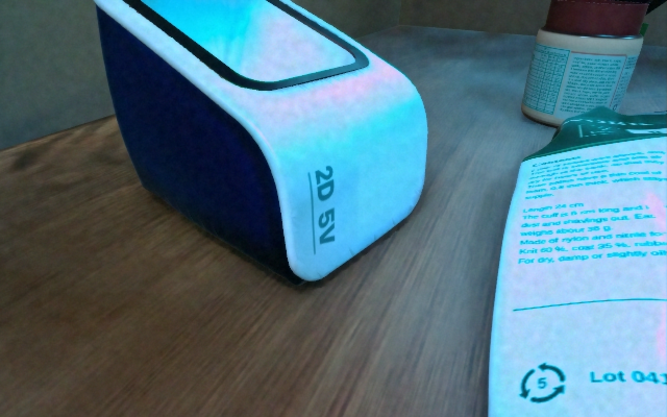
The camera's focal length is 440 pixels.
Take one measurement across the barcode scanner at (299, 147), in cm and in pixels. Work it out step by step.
Actual size ≈ 13.6 cm
Endpoints: (98, 21), (408, 215)
Size in pixels = √((408 - 98)² + (215 - 21)²) = 366 px
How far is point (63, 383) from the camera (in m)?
0.117
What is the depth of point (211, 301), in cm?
14.7
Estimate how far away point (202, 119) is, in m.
0.139
